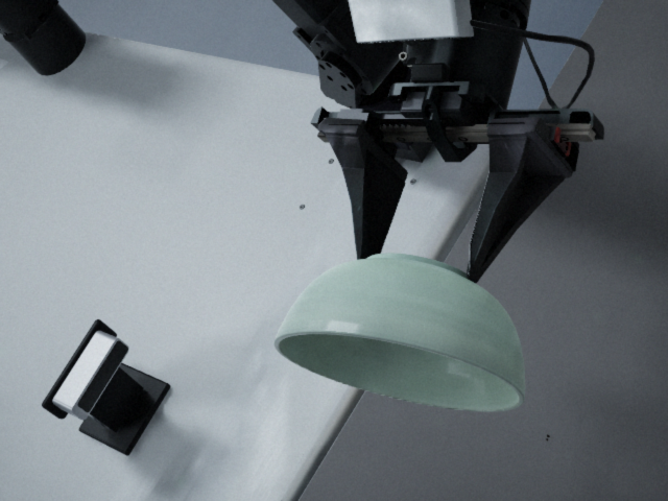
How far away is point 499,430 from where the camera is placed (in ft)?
2.783

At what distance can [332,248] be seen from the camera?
1.012 meters

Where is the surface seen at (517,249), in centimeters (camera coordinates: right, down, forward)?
(13.7, 0.0, 92.8)

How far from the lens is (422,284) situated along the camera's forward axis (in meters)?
0.611

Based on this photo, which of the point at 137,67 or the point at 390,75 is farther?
the point at 137,67

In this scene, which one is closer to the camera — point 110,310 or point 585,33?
point 585,33

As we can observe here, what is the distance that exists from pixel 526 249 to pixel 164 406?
12.46 inches

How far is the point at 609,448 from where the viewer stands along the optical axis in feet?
2.632

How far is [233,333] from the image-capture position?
39.78 inches

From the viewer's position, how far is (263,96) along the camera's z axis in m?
1.158

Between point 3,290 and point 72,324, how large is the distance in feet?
0.358

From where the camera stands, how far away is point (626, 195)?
0.908 m

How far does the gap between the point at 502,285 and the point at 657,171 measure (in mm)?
140

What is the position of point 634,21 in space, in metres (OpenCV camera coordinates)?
(0.242, -0.185, 1.001)

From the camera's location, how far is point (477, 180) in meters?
0.987

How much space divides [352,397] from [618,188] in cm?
25.0

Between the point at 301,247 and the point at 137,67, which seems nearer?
the point at 301,247
